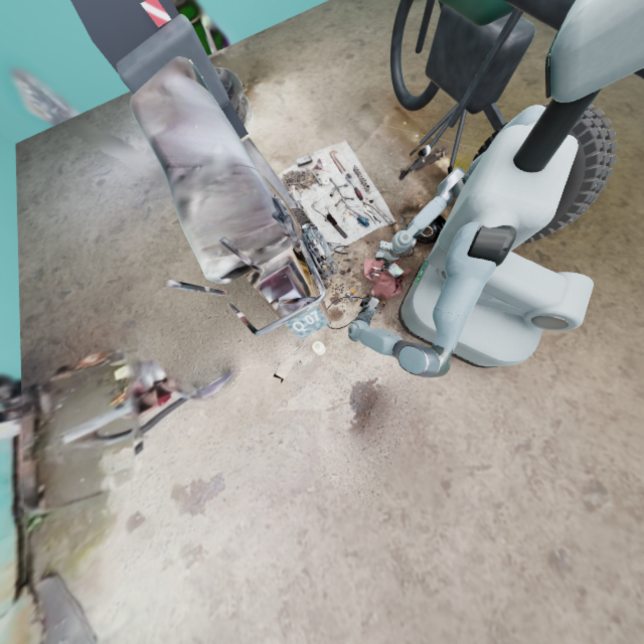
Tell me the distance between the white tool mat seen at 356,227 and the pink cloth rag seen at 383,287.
0.515 meters
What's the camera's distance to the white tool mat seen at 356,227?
1.411 meters
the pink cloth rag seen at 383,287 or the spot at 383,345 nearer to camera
the spot at 383,345
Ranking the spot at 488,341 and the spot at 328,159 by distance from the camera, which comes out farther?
the spot at 328,159
